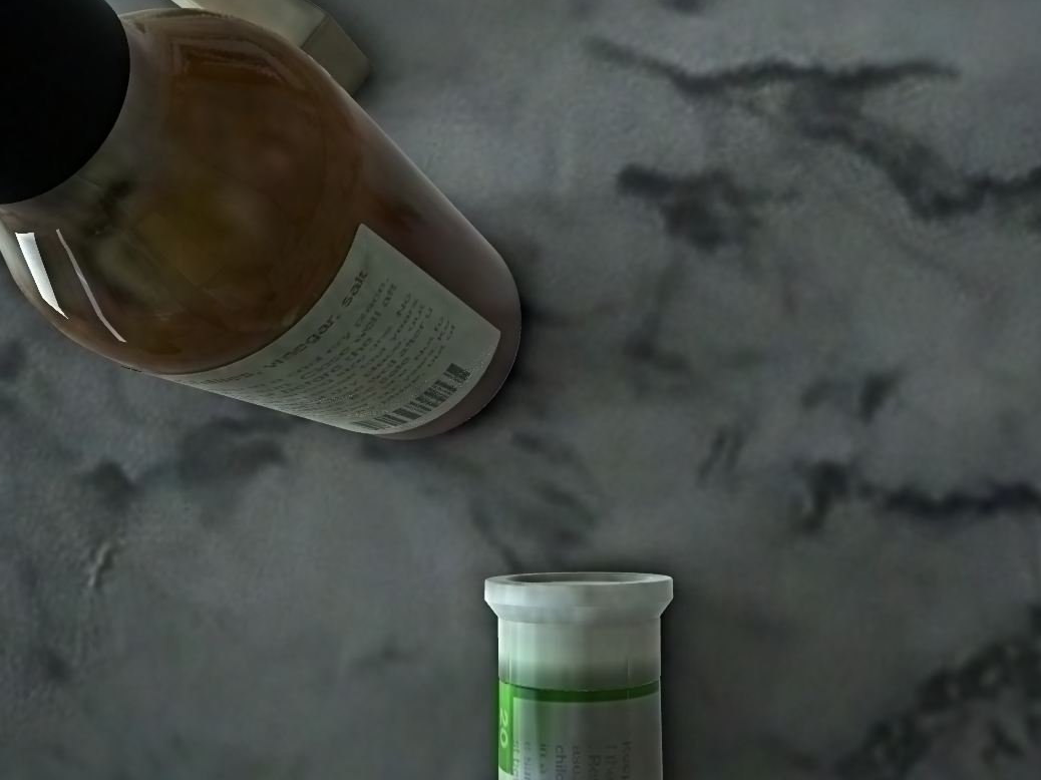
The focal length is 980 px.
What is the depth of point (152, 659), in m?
0.208
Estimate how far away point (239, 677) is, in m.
0.203
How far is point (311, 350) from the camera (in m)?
0.133
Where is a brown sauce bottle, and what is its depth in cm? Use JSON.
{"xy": [181, 220], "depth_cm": 10.9}
